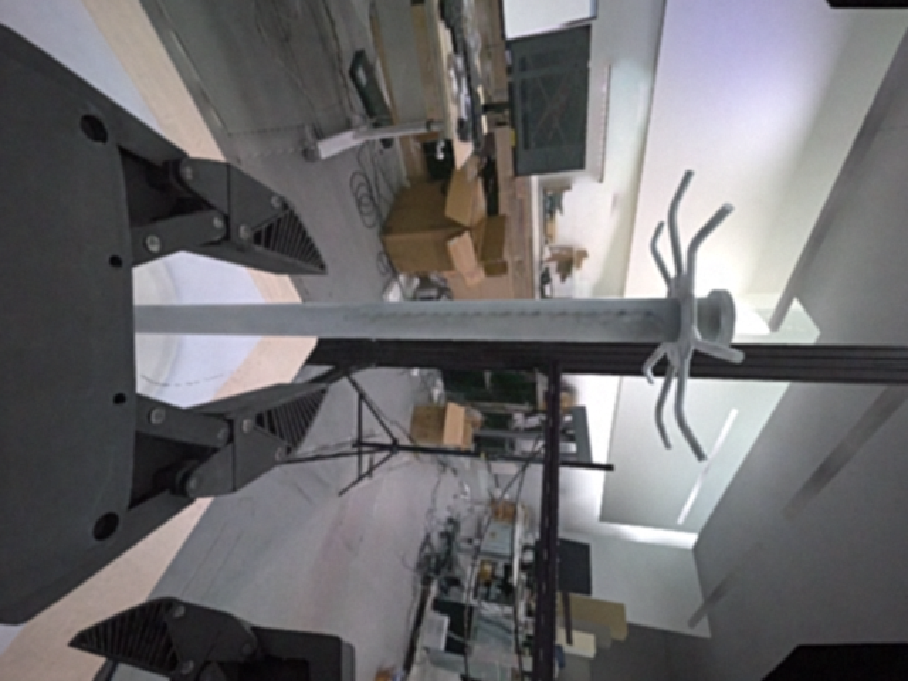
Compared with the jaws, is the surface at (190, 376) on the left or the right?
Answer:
left
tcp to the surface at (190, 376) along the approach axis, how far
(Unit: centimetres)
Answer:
approximately 18.3 cm
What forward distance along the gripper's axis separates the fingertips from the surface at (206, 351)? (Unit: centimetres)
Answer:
approximately 20.2 cm
